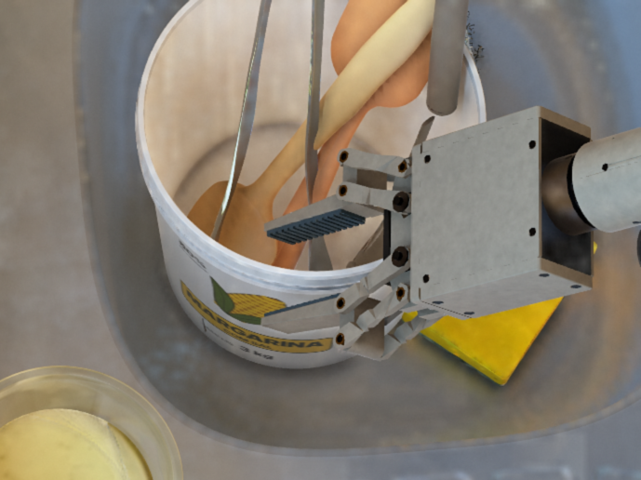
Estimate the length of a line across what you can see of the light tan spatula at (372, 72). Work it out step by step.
True size ≈ 2.2 cm
Endpoints: (354, 55), (383, 83)
Apparent size = √((383 − 354)² + (83 − 55)²) = 40 px
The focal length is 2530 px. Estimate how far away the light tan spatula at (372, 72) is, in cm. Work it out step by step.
Depth = focal length × true size / apparent size = 2530 × 2.2 / 40 = 139.2 cm
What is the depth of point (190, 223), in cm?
131.0
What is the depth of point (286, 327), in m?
1.301
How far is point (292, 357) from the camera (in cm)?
146.5
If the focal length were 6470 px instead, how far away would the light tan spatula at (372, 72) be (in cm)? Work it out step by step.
Depth = focal length × true size / apparent size = 6470 × 2.2 / 40 = 355.9 cm
